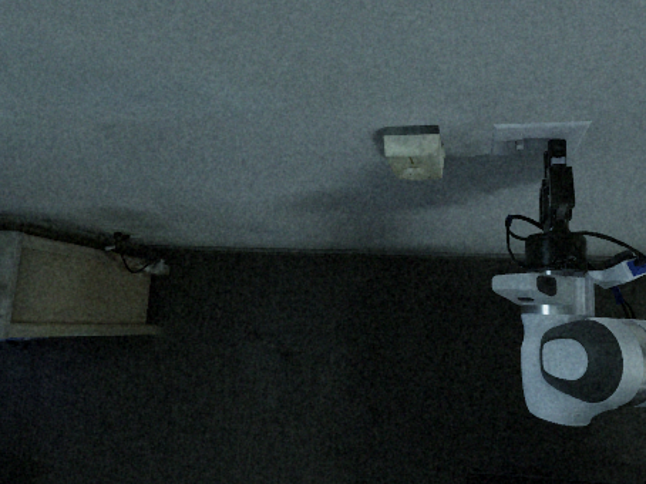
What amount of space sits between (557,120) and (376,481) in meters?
1.571

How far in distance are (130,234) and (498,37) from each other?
1.561 m

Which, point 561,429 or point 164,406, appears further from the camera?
point 164,406

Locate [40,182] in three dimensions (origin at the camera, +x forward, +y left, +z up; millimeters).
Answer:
(1162, 621, 130)

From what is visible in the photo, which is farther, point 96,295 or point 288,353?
point 288,353

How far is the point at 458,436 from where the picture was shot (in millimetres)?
1788

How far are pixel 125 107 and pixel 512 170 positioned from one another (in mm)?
592

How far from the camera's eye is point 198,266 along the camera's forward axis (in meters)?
2.179

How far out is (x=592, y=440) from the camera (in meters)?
1.672

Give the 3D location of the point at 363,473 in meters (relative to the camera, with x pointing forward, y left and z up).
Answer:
(1.856, -0.146, -0.833)

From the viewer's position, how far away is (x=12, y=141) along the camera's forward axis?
883 mm

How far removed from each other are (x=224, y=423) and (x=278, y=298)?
1.739 ft

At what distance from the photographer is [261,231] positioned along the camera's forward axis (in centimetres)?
160.4

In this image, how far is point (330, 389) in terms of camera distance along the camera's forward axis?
6.363ft

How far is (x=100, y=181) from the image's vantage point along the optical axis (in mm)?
1112

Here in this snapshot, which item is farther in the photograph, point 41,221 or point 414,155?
point 41,221

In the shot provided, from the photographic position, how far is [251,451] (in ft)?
6.508
